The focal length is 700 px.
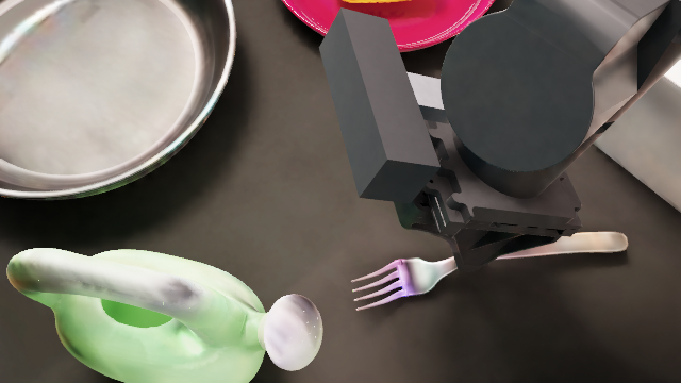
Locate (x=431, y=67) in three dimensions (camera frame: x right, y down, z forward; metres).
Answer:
(0.068, -0.093, 0.527)

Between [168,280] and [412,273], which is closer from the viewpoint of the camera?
[168,280]

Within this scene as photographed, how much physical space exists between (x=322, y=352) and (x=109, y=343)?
13.5cm

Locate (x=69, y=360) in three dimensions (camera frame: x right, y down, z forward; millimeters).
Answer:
(-167, 104, 434)

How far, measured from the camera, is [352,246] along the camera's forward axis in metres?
0.47

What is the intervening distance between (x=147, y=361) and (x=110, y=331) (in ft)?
0.08

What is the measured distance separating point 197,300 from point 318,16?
0.28 metres

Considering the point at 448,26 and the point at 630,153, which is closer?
the point at 630,153

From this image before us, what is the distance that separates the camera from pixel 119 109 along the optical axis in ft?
1.65

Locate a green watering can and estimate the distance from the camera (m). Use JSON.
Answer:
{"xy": [127, 293], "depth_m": 0.328}

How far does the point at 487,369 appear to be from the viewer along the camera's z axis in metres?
0.44

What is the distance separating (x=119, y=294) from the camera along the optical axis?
0.33 meters

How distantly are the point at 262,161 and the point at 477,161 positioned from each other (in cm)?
19.6

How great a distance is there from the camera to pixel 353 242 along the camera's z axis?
1.539 ft

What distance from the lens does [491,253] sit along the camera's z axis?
42.8 cm

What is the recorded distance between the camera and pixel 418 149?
0.927 feet

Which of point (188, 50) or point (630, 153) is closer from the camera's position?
point (630, 153)

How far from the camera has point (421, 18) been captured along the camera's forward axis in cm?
54.1
